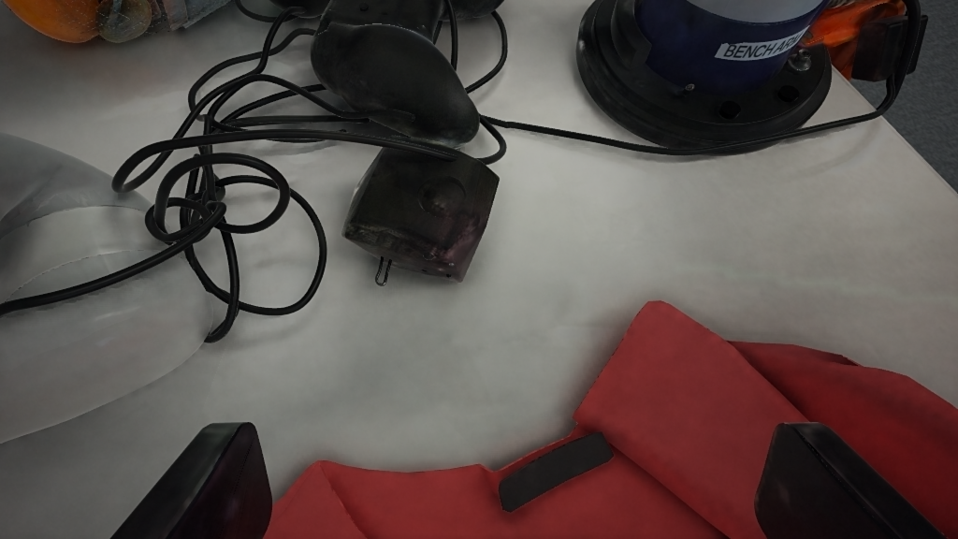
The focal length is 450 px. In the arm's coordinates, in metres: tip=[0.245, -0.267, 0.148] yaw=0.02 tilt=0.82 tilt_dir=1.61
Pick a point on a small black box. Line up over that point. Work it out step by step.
Small black box: pixel (415, 219)
Spot straight below the gripper: (496, 451)
Offset right in the picture ≈ -0.034 m
Offset up in the picture ≈ 0.092 m
Picture right, in the arm's axes = (cos(yaw), sin(yaw)) = (cos(0.02), sin(0.02)) = (1.000, 0.020)
Picture up, in the arm's axes = (-sin(yaw), cos(yaw)) = (-0.020, 1.000)
Move = offset right * picture right + offset up * picture up = -0.034 * (1.000, 0.020) + 0.092 * (-0.020, 1.000) = (-0.036, 0.091) m
New position = tip + move = (0.245, -0.267) + (-0.036, 0.091) = (0.209, -0.176) m
Distance to move = sqrt((-0.036)^2 + 0.091^2) = 0.098 m
Already lined up (within 0.02 m)? 0.098 >= 0.02, so no
